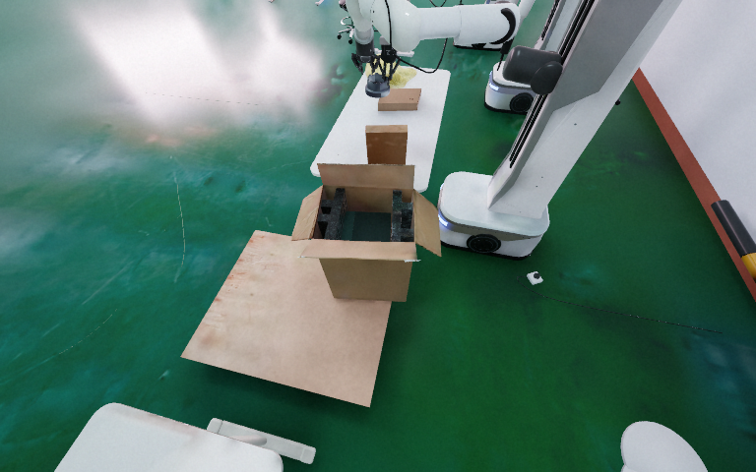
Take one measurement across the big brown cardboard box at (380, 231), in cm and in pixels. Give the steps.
True span: about 61.8 cm
Edge pixels: (293, 230), (439, 233)
Apparent span = sqrt((439 - 293)^2 + (233 - 230)^2) = 146 px
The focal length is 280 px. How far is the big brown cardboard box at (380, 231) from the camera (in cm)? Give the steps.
Distance = focal length * true span / apparent span = 280 * 61.8 / 146 = 118.5 cm
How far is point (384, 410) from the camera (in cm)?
137.6
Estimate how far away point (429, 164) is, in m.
1.378
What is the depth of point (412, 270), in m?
1.818
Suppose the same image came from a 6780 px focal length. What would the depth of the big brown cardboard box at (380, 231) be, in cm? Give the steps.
Distance = focal length * true span / apparent span = 6780 * 61.8 / 146 = 2869.9 cm
